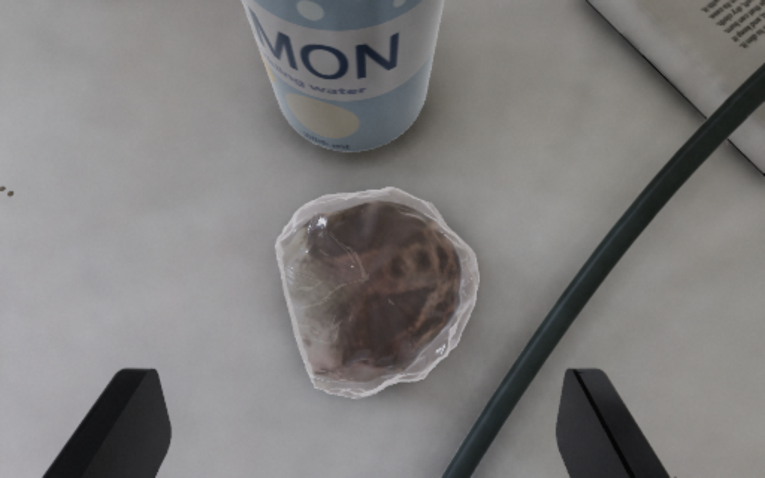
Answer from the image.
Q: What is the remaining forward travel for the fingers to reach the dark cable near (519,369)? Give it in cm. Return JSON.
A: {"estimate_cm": 3.8}
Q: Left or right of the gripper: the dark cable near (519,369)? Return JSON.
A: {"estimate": "right"}
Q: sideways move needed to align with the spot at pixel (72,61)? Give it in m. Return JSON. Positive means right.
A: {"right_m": -0.138}
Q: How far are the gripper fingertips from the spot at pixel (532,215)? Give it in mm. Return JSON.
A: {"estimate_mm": 121}
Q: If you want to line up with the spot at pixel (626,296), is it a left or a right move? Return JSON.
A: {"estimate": "right"}
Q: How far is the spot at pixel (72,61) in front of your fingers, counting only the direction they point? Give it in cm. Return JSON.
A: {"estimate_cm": 14.5}
